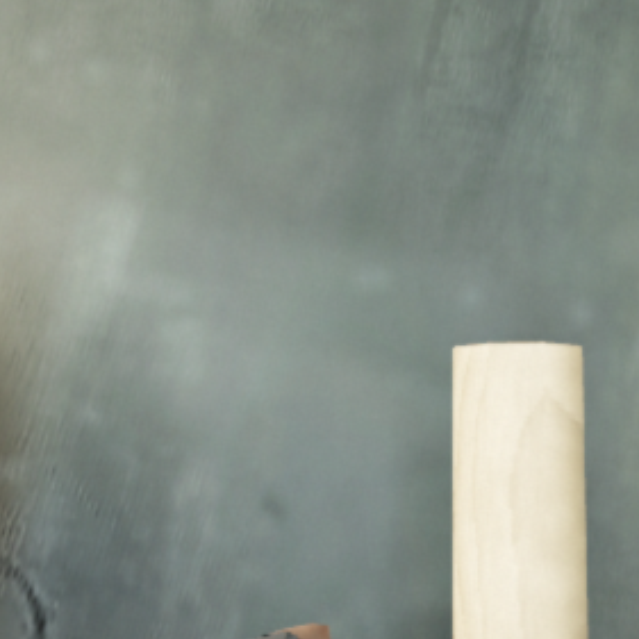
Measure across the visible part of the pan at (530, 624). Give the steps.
Real span ~ 1.7 cm
Edge pixels: (453, 535), (586, 535)
Span in pixels = 586 - 453 = 133 px
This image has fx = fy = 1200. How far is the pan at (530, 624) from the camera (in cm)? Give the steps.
Distance from the camera = focal length * real span / span in pixels = 1200 * 1.7 / 133 = 15.3 cm
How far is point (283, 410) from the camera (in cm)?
21.8
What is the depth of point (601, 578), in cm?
21.2
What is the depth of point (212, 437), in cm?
21.8
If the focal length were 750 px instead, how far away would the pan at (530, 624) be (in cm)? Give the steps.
Distance from the camera = focal length * real span / span in pixels = 750 * 1.7 / 133 = 9.6 cm
